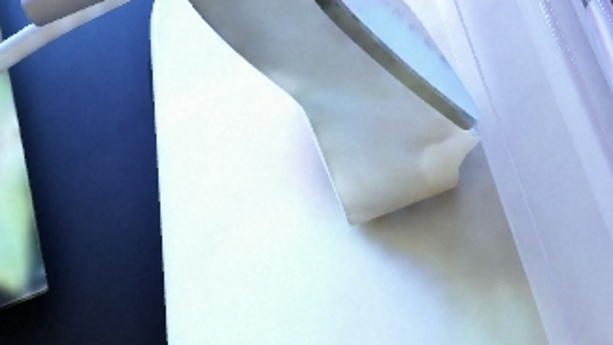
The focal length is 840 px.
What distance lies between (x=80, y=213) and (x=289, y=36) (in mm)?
105

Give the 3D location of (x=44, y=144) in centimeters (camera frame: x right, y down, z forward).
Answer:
(-7.1, -0.8, 23.1)

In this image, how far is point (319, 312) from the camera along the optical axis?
180 millimetres

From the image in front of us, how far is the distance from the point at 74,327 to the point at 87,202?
3.4 cm

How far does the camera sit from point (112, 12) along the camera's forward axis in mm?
251

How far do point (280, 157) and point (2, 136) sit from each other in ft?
0.256

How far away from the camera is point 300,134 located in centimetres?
20.4

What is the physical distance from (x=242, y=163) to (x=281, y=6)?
0.078 meters

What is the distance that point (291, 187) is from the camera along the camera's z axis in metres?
0.197

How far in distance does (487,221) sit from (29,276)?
0.357ft

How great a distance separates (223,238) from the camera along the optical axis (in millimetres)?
193

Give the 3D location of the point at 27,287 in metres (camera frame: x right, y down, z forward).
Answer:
(-0.066, 0.027, 0.201)

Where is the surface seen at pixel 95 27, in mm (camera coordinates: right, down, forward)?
(-62, -42, 249)

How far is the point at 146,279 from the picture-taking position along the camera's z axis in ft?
0.671

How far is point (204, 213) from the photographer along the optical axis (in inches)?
7.77

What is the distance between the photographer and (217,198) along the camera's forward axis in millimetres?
199

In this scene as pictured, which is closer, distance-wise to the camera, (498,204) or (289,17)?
(289,17)

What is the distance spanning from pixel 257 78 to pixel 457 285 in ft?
0.247

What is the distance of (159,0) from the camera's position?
23.4 centimetres
